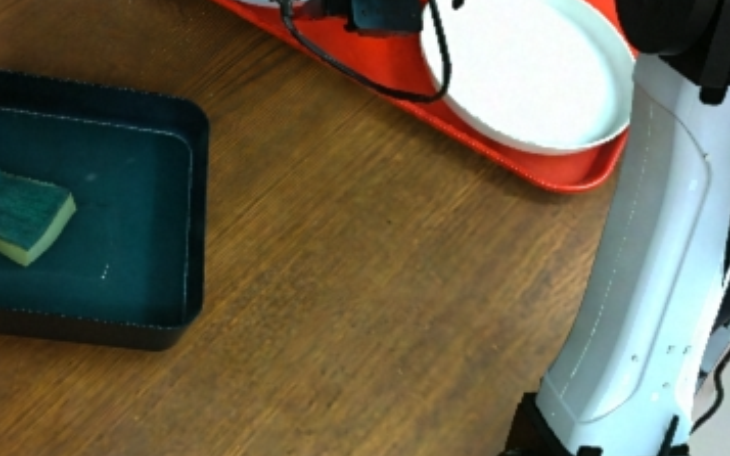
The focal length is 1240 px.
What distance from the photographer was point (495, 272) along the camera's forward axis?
2.904 ft

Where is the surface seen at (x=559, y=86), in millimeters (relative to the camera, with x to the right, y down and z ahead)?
(155, -113, 1006)

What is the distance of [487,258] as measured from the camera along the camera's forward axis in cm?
89.1

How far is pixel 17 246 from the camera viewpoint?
752mm

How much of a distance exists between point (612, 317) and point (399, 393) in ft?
0.822

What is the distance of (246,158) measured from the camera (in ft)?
2.889

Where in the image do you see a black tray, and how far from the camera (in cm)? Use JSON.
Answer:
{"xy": [115, 293], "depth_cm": 77.2}

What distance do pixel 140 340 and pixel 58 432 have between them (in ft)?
0.242

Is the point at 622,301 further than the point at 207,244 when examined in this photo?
No

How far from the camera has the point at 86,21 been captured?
2.993 ft

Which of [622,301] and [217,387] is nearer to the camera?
[622,301]

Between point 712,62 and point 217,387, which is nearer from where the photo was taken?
point 712,62

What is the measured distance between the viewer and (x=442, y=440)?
31.19 inches

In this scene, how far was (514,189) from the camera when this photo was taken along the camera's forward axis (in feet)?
3.075

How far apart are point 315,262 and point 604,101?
1.008 feet

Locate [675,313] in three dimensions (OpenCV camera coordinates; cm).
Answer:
(14.1, 3.9, 56.6)

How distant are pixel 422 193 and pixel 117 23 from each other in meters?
0.259

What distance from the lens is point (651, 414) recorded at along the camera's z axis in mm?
593
